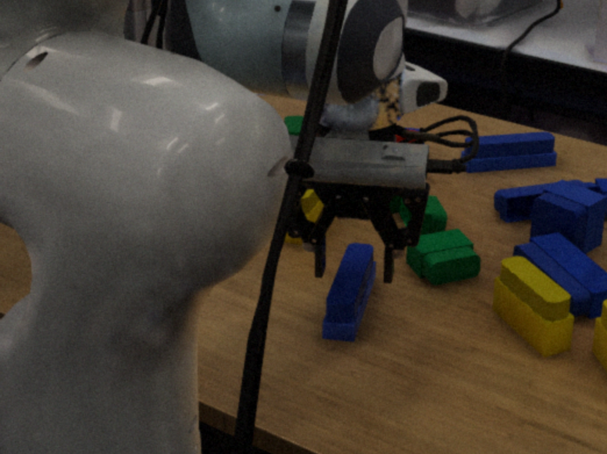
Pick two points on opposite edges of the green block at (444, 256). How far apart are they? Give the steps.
Physical span: about 7.6 cm
Edges: (408, 264), (474, 251)
Apparent span = sqrt((474 - 408)^2 + (264 - 251)^2) = 67 px
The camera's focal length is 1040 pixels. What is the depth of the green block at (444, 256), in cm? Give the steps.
Depth = focal length * physical span / apparent span = 1040 * 7.6 / 67 = 118.0 cm
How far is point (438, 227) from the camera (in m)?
1.21
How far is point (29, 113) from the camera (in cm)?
47.7
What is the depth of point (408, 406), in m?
0.92
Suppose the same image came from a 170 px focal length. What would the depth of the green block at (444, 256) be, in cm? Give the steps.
Depth = focal length * physical span / apparent span = 170 * 7.6 / 67 = 19.3 cm
